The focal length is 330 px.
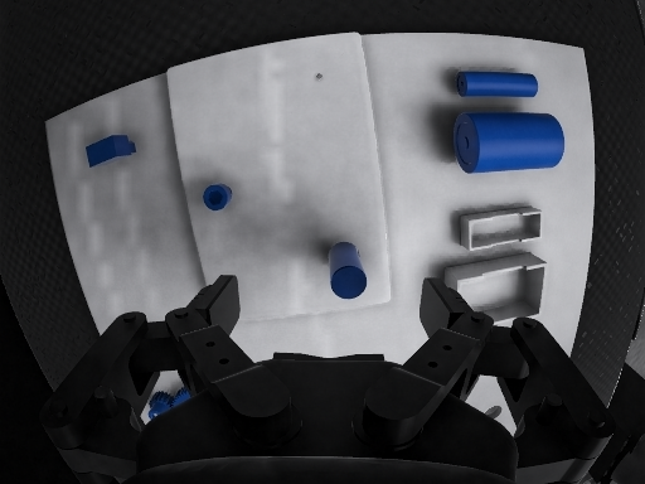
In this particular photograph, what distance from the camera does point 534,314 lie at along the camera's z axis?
18.5cm

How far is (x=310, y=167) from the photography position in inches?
6.50

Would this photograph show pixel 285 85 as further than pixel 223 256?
No

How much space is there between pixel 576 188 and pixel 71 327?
40.7cm

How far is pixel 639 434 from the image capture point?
275 millimetres

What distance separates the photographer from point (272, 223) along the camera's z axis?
0.569 ft

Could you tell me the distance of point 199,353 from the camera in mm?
76

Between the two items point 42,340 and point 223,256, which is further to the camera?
point 42,340

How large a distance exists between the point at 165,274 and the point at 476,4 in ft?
0.87

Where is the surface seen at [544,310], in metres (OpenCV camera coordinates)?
(0.168, 0.052, 0.207)

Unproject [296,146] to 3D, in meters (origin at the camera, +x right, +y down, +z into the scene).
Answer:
(-0.013, -0.048, 0.162)

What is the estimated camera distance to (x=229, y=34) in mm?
161

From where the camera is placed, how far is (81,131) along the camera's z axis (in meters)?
0.17

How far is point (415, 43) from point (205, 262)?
173 millimetres

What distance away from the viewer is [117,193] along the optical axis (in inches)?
7.10

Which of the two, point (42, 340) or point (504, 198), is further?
point (42, 340)

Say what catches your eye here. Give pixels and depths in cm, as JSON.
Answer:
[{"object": "thick blue cylinder", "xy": [525, 146], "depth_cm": 14.3}, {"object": "small blue cylinder", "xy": [214, 194], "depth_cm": 15.8}, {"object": "thin blue cylinder", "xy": [496, 80], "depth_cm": 15.0}]

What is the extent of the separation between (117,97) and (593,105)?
0.33 metres
